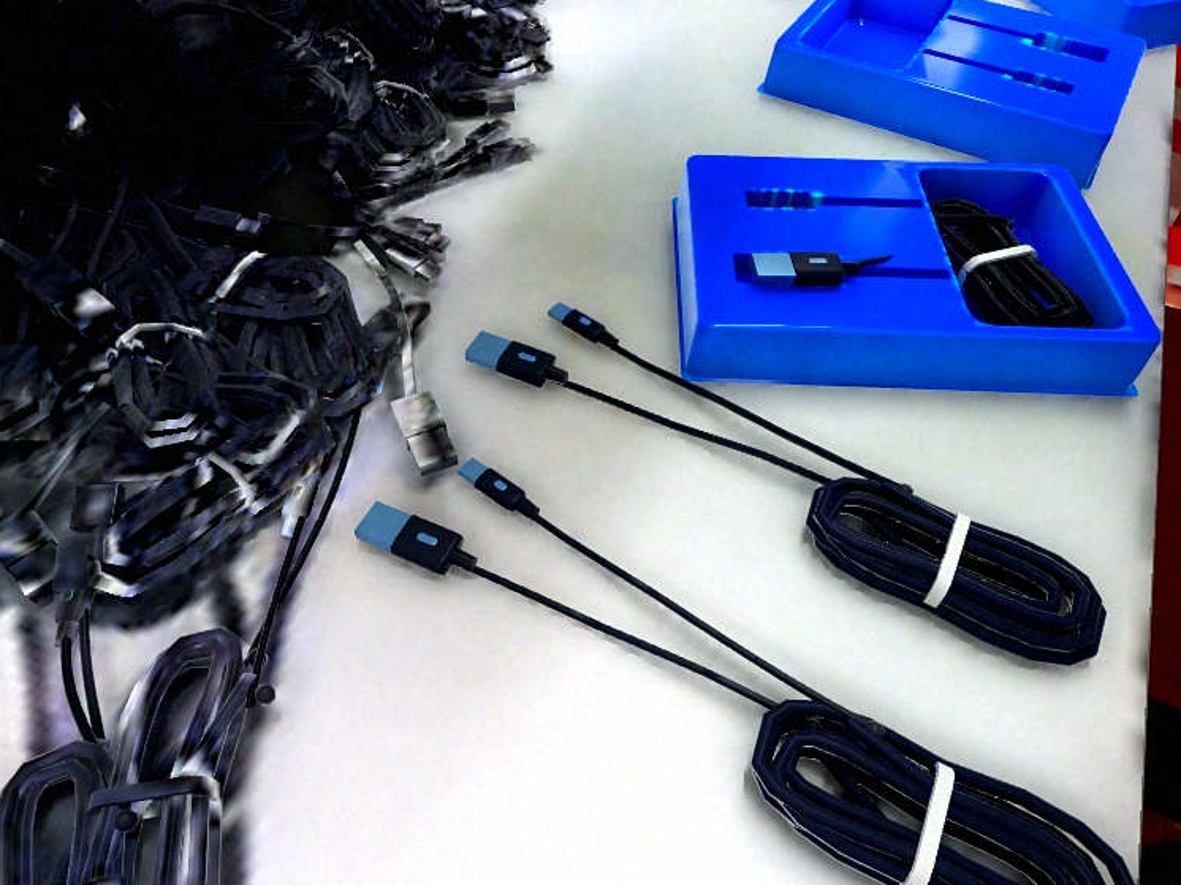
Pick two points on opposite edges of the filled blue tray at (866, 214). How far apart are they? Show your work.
Physical size: about 14.6 cm
Edge pixels: (676, 266), (1131, 282)
Size in the image = sqrt((1131 - 676)^2 + (282 - 266)^2) = 455 px
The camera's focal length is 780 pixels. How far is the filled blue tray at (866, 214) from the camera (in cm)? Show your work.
Distance = focal length * physical size / size in the image = 780 * 14.6 / 455 = 25.0 cm
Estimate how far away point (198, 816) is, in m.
0.166
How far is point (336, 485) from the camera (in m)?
0.223
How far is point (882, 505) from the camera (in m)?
0.213
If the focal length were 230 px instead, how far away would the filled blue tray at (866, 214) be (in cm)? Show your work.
Distance = focal length * physical size / size in the image = 230 * 14.6 / 455 = 7.4 cm
